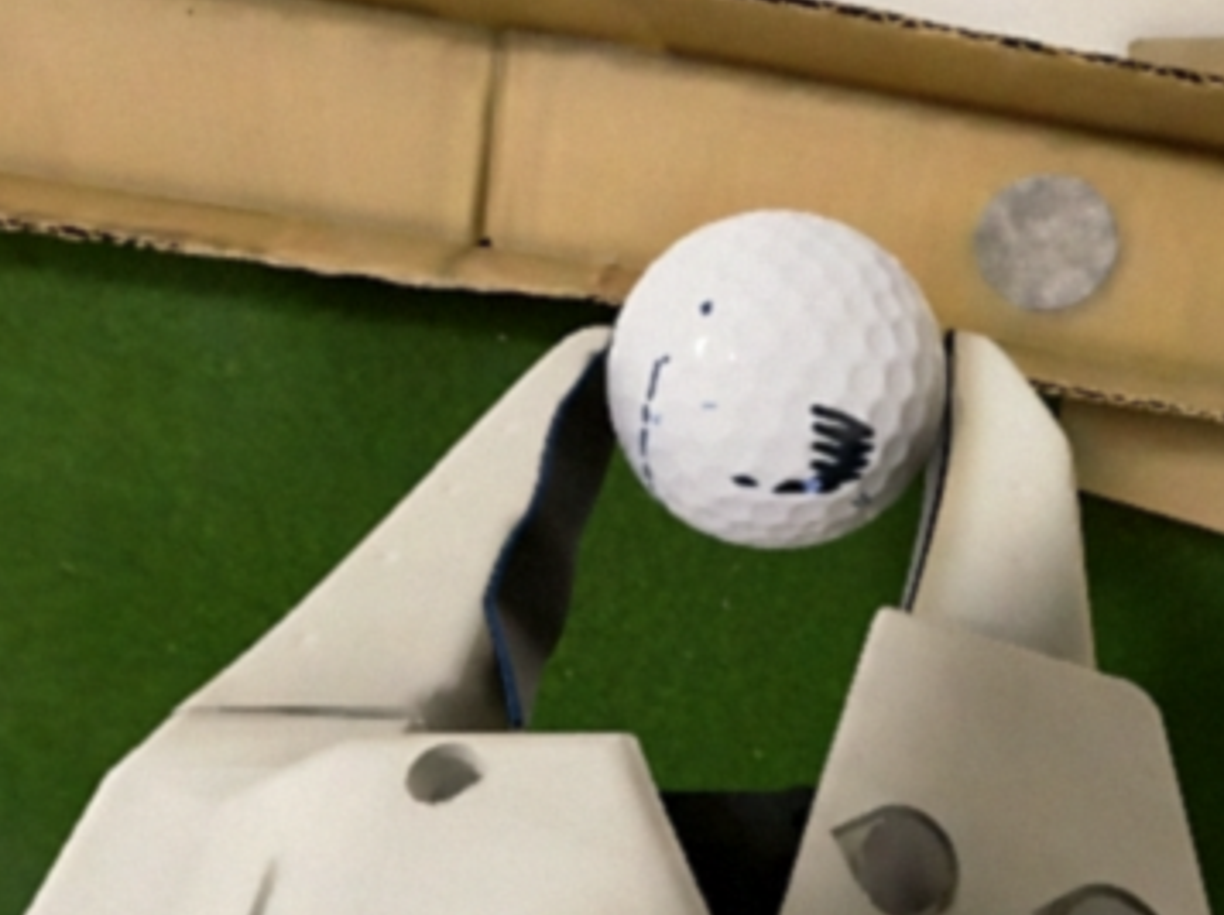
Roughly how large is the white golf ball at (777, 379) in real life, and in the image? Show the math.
Real size ≈ 3.9 cm
Edge pixels: (658, 260), (897, 499)
Size in the image = sqrt((897 - 658)^2 + (499 - 260)^2) = 338 px
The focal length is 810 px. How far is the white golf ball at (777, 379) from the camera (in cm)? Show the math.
Distance from the camera = focal length * real size / size in the image = 810 * 3.9 / 338 = 9.3 cm
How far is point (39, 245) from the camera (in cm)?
19.0
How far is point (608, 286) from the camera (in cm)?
17.0
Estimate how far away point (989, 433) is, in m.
0.087
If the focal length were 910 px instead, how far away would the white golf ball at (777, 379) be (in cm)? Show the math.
Distance from the camera = focal length * real size / size in the image = 910 * 3.9 / 338 = 10.5 cm
